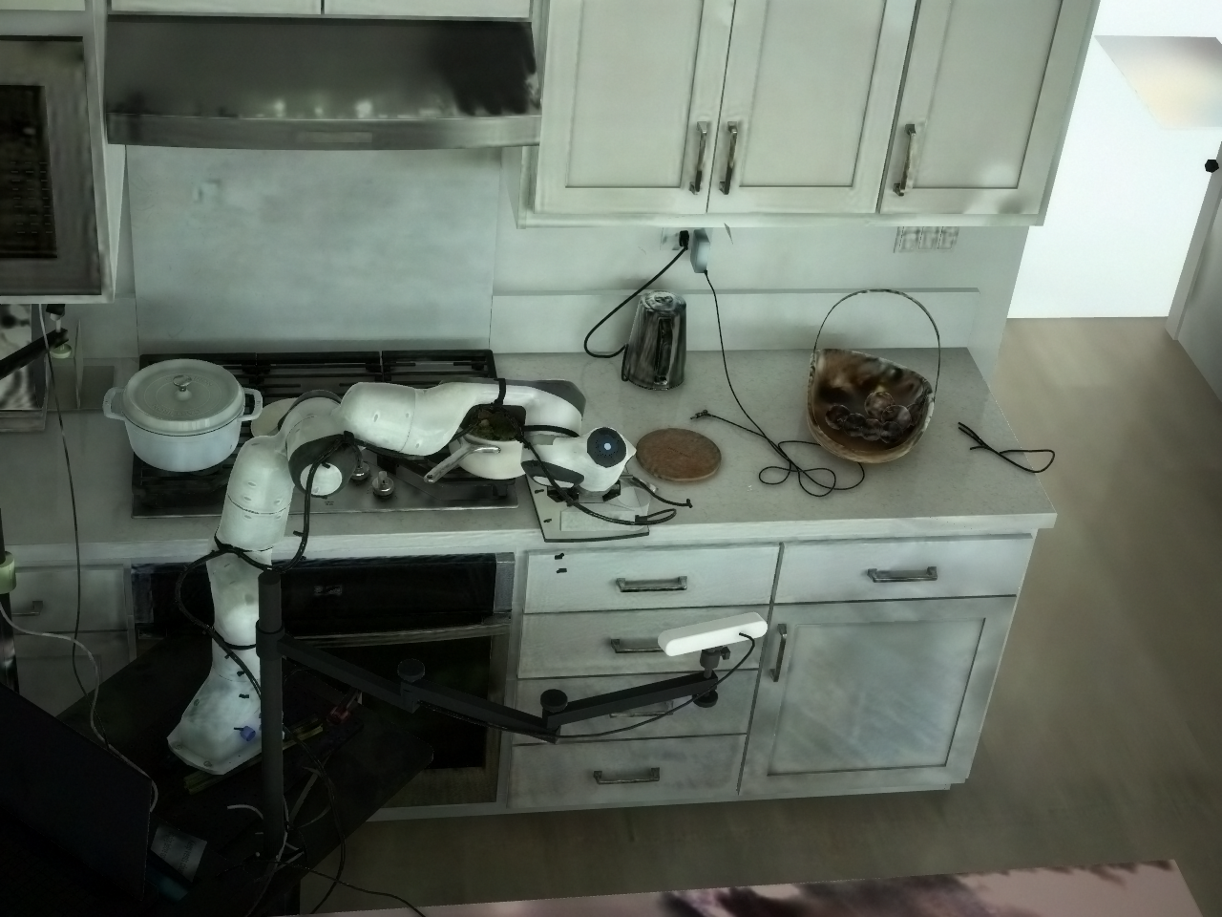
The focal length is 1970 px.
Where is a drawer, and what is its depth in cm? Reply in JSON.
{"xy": [710, 767], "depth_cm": 444.8}
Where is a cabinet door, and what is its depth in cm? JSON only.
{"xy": [979, 84], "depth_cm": 386.8}
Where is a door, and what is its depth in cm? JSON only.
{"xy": [882, 665], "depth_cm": 435.1}
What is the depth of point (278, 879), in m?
3.412
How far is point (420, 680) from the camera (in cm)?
303.8
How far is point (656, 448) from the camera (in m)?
4.167
